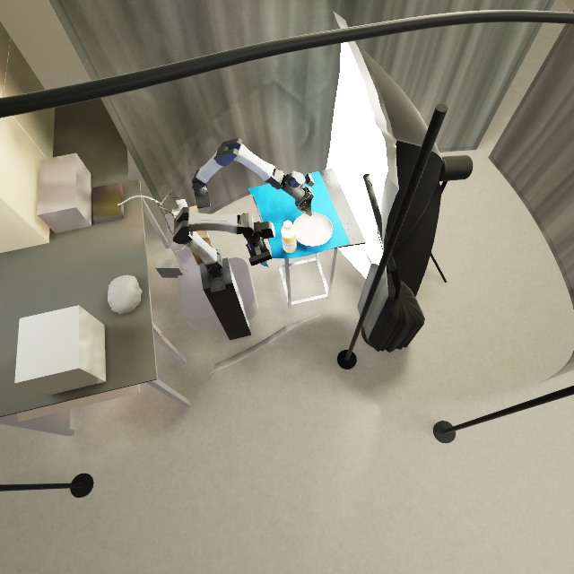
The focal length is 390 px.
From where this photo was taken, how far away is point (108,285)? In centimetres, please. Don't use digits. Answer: one hundred eighty-two centimetres
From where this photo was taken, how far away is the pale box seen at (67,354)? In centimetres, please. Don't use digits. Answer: one hundred fifty centimetres
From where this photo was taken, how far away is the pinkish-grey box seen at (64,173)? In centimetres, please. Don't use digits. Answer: two hundred centimetres
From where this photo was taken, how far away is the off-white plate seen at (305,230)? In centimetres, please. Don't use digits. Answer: one hundred ninety-three centimetres
